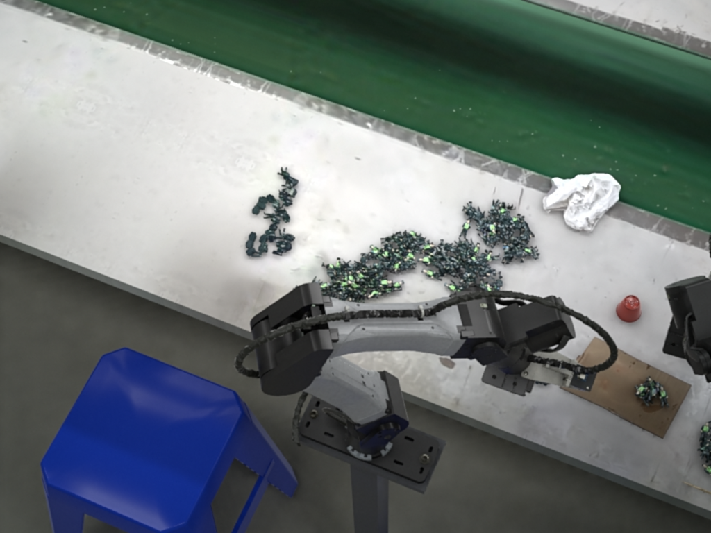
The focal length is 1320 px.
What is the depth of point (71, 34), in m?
2.309
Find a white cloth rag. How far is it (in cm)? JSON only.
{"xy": [586, 205], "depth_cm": 209.4}
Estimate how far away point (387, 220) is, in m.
2.112
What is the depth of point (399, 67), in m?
2.265
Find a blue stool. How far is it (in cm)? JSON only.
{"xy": [141, 445], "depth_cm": 223.4}
